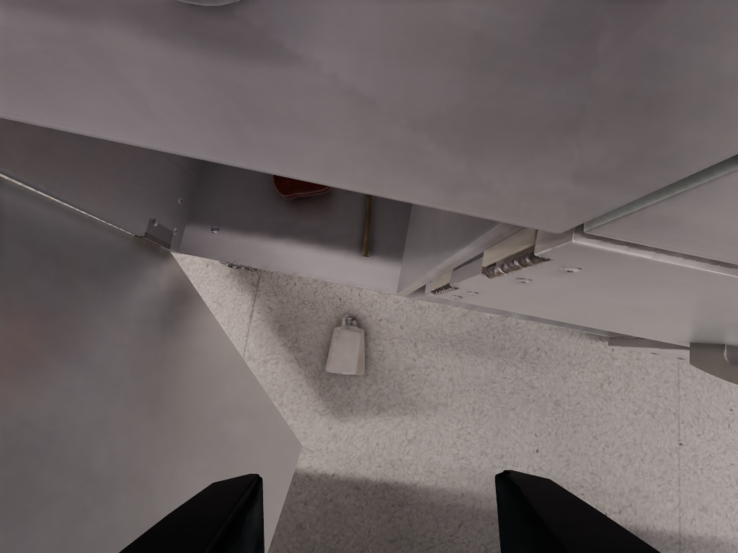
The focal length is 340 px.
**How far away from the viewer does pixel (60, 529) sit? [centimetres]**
10.0 cm

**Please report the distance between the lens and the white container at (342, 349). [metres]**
0.427 m

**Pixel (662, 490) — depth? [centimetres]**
47.4 cm

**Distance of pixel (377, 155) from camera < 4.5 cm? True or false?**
false

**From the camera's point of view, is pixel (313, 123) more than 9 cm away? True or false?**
false

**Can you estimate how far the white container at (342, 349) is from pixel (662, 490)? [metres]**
0.488 m

